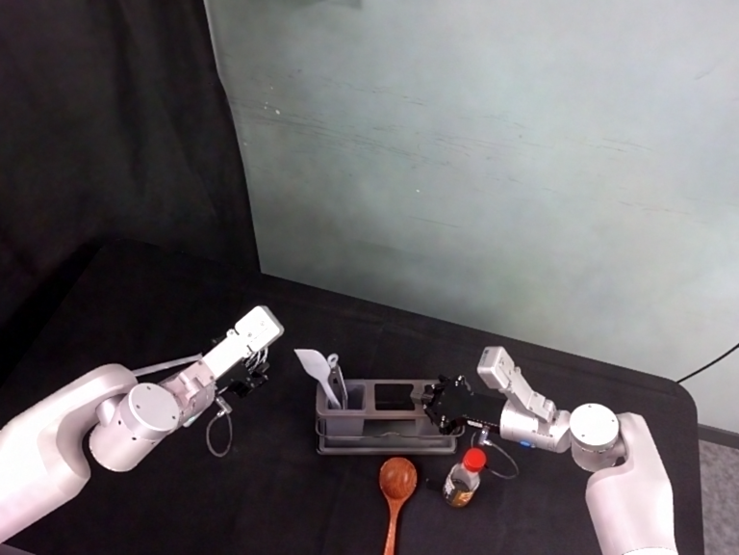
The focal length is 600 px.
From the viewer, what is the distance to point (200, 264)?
1.249 metres

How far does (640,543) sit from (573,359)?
0.537 meters

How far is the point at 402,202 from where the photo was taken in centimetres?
138.4

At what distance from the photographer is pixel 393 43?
1069mm

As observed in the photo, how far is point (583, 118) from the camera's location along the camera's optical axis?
3.579 ft

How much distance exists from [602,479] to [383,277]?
3.193ft

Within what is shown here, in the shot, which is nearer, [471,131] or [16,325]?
[471,131]

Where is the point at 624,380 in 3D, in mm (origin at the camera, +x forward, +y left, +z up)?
(1141, -481, -194)

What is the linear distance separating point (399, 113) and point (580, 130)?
1.121 feet

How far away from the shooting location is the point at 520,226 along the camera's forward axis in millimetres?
1351

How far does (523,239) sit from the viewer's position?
137.9cm

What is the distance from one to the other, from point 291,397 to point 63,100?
0.676 meters

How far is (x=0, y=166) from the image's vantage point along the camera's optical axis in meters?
1.079

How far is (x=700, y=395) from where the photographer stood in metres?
1.701

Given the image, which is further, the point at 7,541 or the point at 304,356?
the point at 7,541

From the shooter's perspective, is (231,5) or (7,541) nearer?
(7,541)

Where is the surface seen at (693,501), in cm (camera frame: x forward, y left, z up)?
(101.3, -54.3, -37.5)
